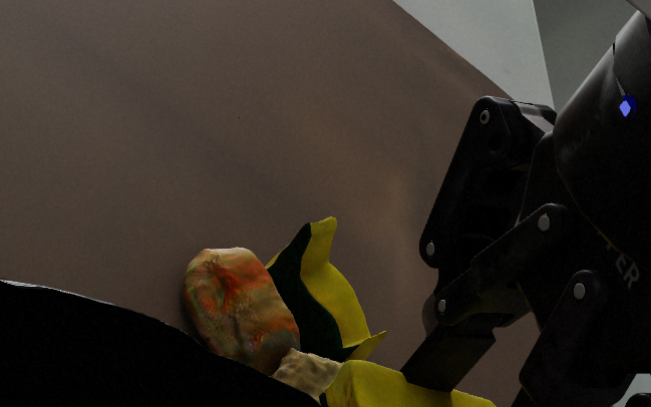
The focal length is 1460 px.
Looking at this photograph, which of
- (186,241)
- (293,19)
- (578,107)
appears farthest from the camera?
(293,19)

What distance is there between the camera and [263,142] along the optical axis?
0.860m

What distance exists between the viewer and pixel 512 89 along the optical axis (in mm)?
1214

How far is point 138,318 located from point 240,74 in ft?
1.406

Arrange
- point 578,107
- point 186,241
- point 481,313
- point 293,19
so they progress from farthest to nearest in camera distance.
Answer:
point 293,19
point 186,241
point 481,313
point 578,107

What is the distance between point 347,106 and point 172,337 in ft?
1.624

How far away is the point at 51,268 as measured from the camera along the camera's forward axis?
2.159 ft

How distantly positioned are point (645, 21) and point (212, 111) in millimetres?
495

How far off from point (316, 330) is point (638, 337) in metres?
0.348

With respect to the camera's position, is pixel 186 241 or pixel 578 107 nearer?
pixel 578 107

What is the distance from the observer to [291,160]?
0.871 meters

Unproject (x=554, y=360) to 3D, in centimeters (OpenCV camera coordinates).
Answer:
(6.5, 4.4, 40.9)

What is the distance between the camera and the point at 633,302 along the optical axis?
0.394 m

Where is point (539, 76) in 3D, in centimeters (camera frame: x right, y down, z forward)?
(18.8, -11.2, 128.2)

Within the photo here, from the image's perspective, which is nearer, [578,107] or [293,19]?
[578,107]

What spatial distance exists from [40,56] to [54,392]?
12.60 inches

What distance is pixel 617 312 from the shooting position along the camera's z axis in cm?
39.9

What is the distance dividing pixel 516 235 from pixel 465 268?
0.039 m

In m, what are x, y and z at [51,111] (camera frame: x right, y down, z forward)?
(-0.135, -0.045, 0.731)

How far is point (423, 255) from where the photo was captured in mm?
471

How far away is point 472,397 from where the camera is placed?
503 mm

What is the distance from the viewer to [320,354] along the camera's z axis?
0.726 metres
